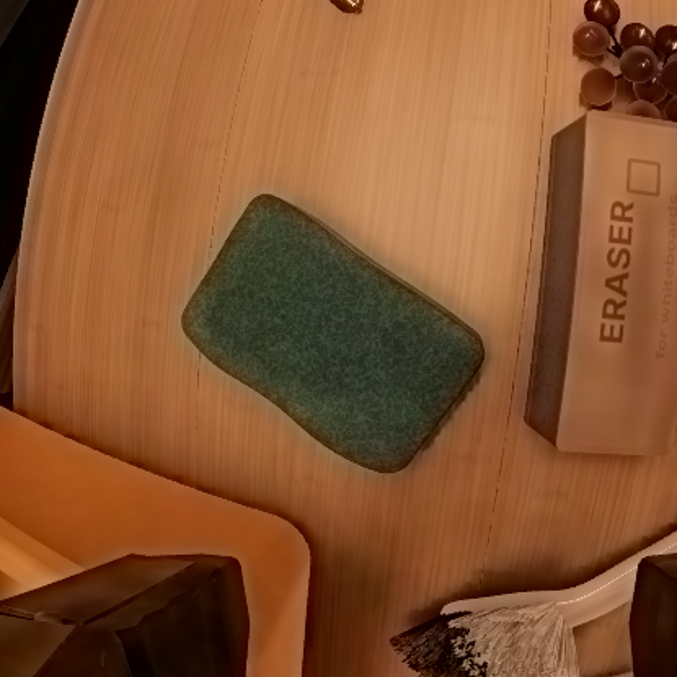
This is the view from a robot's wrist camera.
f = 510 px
What's the length of the vector from the spot at pixel x=390, y=283 to the scrub brush at x=457, y=640? Round it.
Answer:
0.15 m
Which sits further from the lens, the scrub brush at x=457, y=640 or the spot at pixel x=641, y=141?
Answer:
the scrub brush at x=457, y=640
What's the distance from my viewpoint to the spot at pixel x=279, y=367? Round it.
Answer:
0.21 m
Is the spot at pixel x=390, y=283 at less than 0.41 m from the camera? True or false?
Answer:
true
Which is closer to where the photo was taken from, the spot at pixel x=116, y=190 or the spot at pixel x=473, y=359?
Answer:
the spot at pixel x=473, y=359
From the camera, how far is the spot at pixel x=490, y=159? Round it.
Answer:
0.20 m
